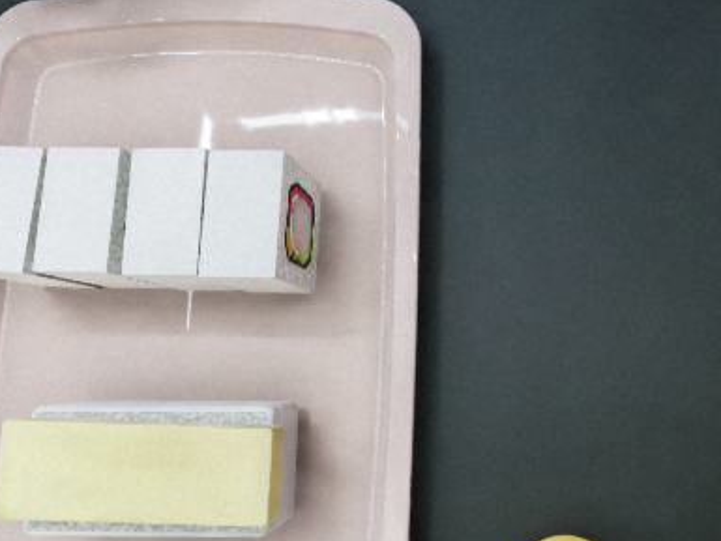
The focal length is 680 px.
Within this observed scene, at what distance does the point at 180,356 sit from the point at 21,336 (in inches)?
2.18

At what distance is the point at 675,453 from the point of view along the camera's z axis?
19.7 cm

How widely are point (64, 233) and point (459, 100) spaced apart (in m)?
0.12

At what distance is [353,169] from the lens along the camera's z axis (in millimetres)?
232

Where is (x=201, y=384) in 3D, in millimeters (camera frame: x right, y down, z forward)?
(-48, 36, 232)

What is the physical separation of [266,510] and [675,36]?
0.641ft

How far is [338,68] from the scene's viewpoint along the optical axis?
23.9 cm

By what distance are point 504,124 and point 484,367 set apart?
8.2cm

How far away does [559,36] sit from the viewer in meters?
0.22

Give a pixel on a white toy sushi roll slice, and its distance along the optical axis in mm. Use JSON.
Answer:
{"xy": [257, 190], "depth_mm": 199}

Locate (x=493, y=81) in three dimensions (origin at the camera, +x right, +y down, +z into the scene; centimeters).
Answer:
(4.6, -6.5, 22.7)

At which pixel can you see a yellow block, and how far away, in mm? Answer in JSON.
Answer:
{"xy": [161, 453], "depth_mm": 197}

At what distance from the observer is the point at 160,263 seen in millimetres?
202

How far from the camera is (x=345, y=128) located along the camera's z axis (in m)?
0.23

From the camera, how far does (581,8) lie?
0.22 meters

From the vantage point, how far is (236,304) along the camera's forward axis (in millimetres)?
233
